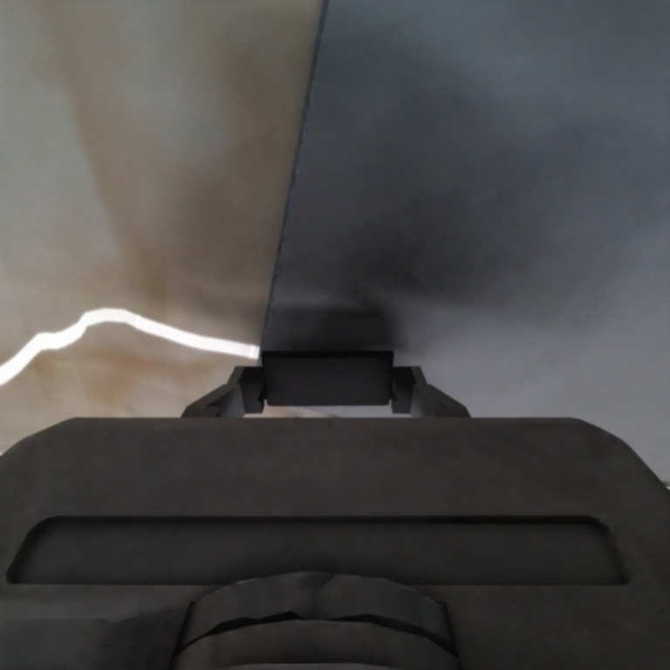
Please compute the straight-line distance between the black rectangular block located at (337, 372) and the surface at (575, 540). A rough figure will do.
It comes to 0.10 m.
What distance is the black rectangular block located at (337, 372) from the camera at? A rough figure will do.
Roughly 0.16 m from the viewpoint.
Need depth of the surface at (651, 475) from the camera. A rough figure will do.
The depth is 0.10 m.
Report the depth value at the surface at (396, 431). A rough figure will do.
The surface at (396, 431) sits about 0.11 m away.
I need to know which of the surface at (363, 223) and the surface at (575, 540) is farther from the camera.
The surface at (363, 223) sits farther back.
